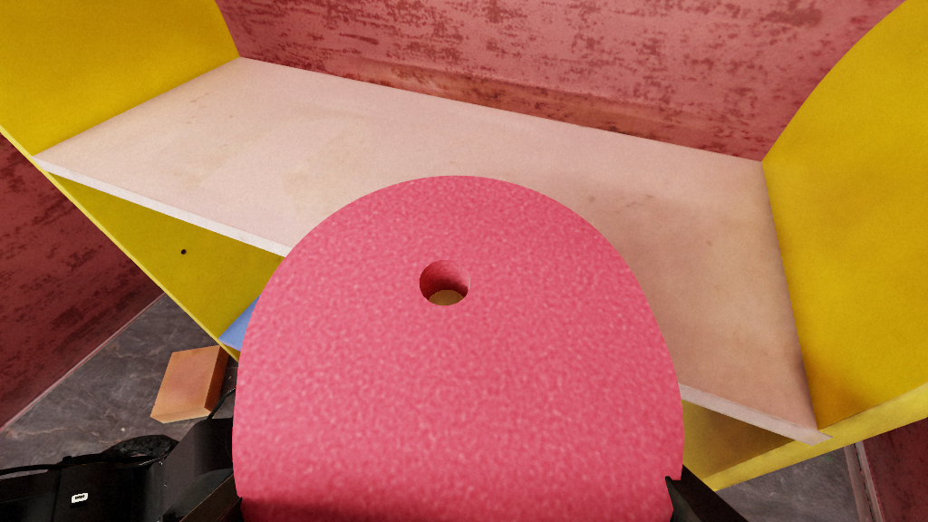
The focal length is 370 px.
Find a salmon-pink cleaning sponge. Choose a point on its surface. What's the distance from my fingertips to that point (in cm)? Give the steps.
Where the fingertips would meet: at (459, 445), depth: about 9.6 cm
Salmon-pink cleaning sponge: at (188, 379), depth: about 54.7 cm
Forward = object depth - fingertip depth = 54.7 - 9.6 = 45.1 cm
Right of the fingertips: about -40.8 cm
Down from the fingertips: about 12.8 cm
Straight-line distance = sqrt(forward^2 + right^2 + down^2) = sqrt(45.1^2 + (-40.8)^2 + 12.8^2) = 62.1 cm
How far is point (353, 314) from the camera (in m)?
0.087
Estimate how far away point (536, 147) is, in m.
0.276
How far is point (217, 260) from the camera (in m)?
0.430
